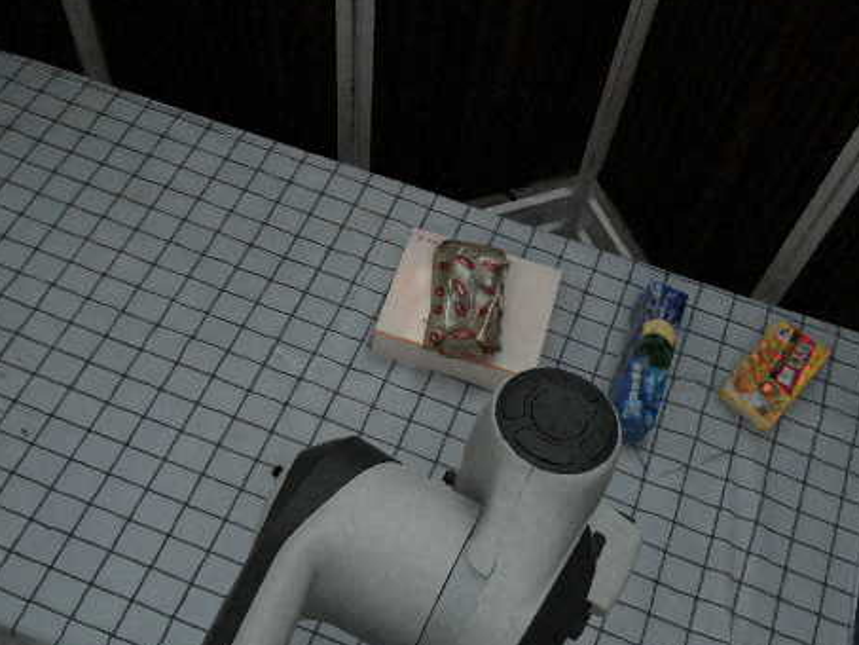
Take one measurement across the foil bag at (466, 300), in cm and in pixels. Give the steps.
Actual size ≈ 8.9 cm
Opposite edges: (430, 296), (502, 305)
Size in pixels = √((502 - 430)² + (305 - 296)²) = 73 px
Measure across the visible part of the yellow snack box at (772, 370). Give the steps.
Actual size ≈ 8.0 cm
Opposite edges: (749, 351), (798, 392)
Size in pixels = √((798 - 749)² + (392 - 351)²) = 64 px
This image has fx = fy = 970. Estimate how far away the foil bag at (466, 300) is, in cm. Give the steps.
Depth = focal length × actual size / size in pixels = 970 × 8.9 / 73 = 118.3 cm
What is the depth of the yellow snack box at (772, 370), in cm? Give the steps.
Depth = focal length × actual size / size in pixels = 970 × 8.0 / 64 = 121.2 cm
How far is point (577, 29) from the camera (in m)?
1.657
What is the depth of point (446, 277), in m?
1.182
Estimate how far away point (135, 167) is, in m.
1.308
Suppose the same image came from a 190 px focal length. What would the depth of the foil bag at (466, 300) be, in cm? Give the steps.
Depth = focal length × actual size / size in pixels = 190 × 8.9 / 73 = 23.2 cm
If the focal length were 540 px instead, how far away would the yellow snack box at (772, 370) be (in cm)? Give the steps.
Depth = focal length × actual size / size in pixels = 540 × 8.0 / 64 = 67.5 cm
